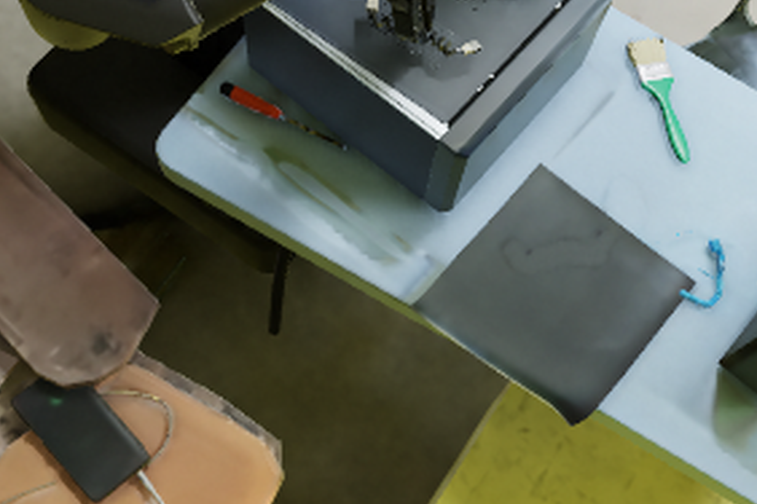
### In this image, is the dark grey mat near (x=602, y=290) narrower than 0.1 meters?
No.

